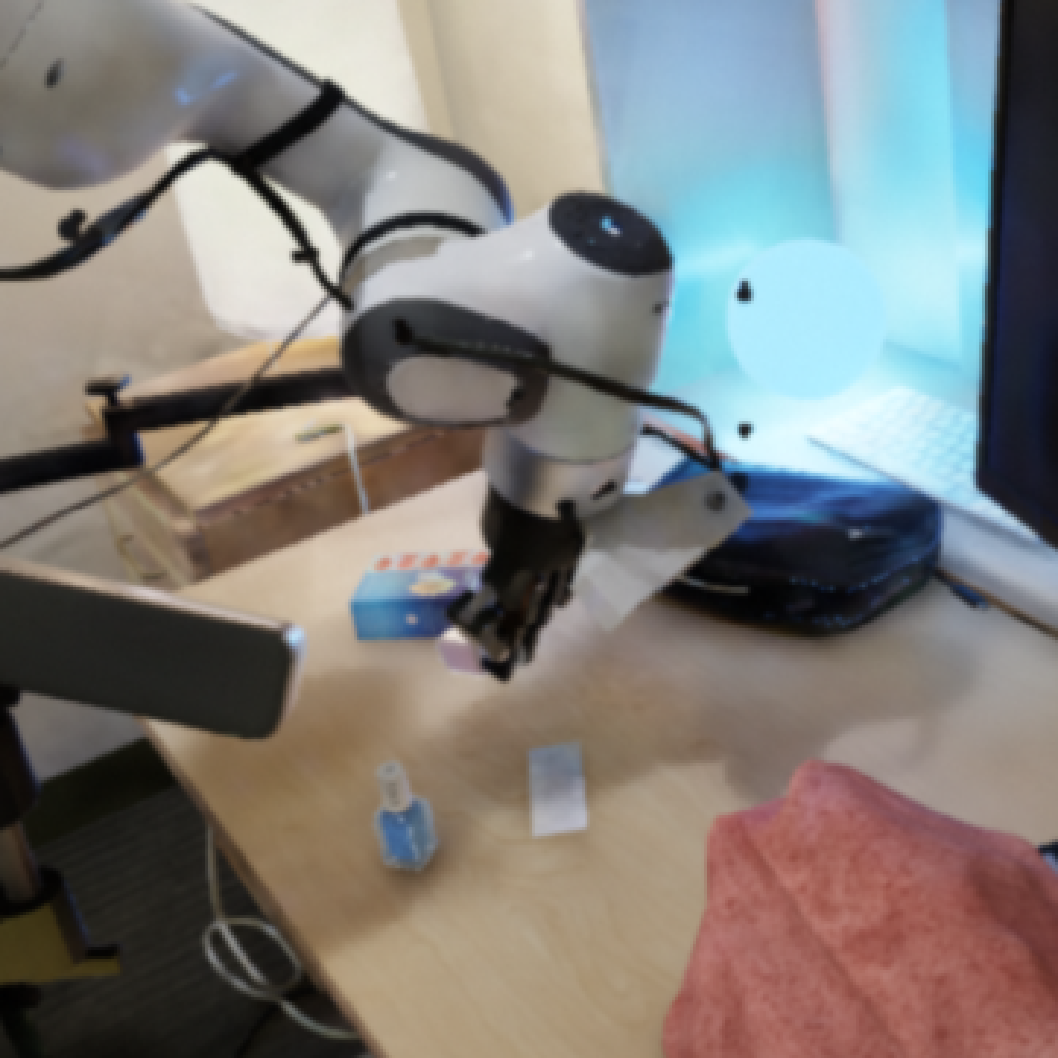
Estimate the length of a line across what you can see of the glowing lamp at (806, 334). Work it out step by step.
Actual size ~ 14.0 cm
Edges: (806, 240), (806, 399)
Size in pixels = 399 - 240 = 159 px
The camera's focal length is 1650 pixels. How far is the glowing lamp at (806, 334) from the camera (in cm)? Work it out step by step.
Distance = focal length * actual size / size in pixels = 1650 * 14.0 / 159 = 145.3 cm
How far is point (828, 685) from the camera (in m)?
1.14
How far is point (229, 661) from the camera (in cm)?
42.9
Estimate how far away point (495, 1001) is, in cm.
92.6
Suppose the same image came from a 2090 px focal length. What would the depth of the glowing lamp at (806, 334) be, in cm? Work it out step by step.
Distance = focal length * actual size / size in pixels = 2090 * 14.0 / 159 = 184.0 cm
